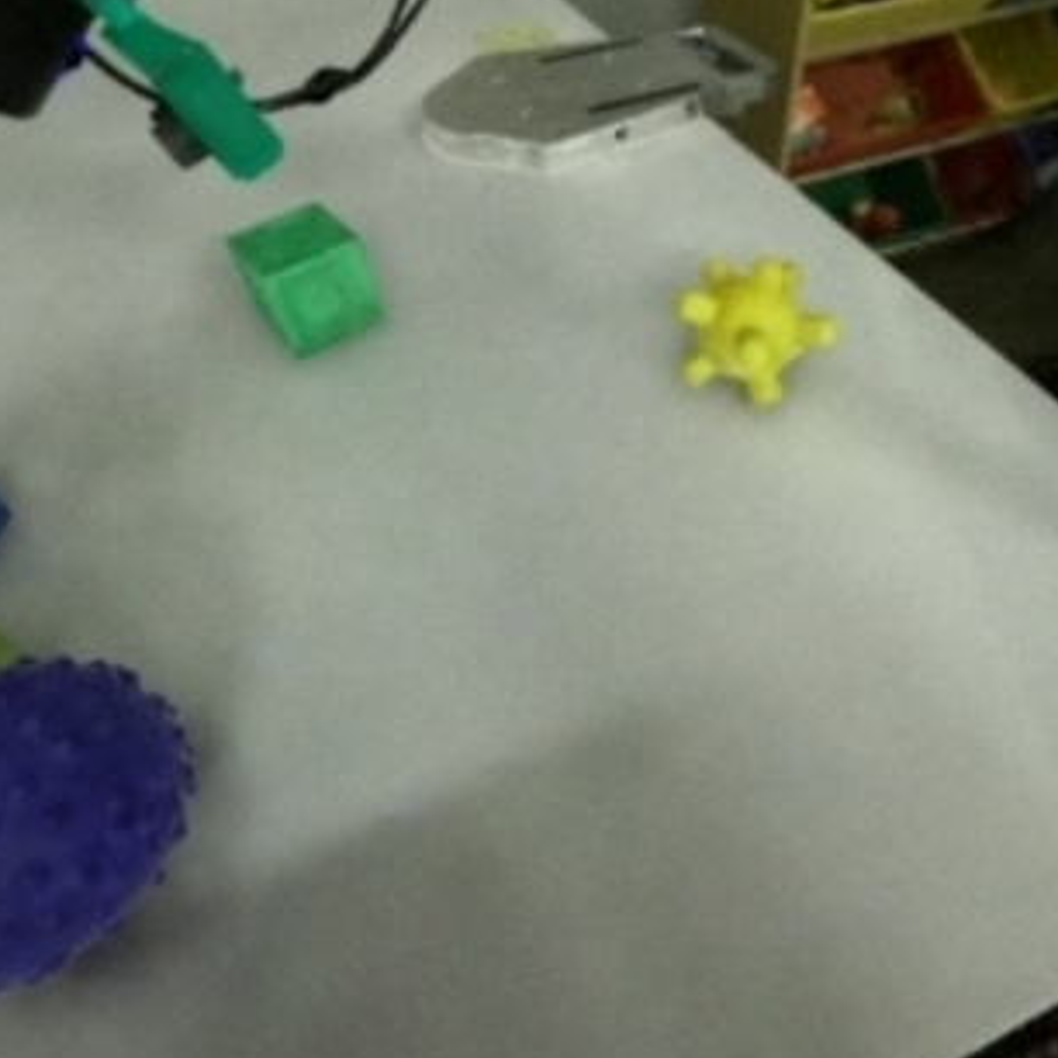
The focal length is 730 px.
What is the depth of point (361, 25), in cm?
76.8
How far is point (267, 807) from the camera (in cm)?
24.6
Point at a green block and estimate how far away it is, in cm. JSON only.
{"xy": [288, 257], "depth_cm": 37.9}
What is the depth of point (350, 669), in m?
0.28
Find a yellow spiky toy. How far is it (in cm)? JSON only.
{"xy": [755, 323], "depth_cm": 32.9}
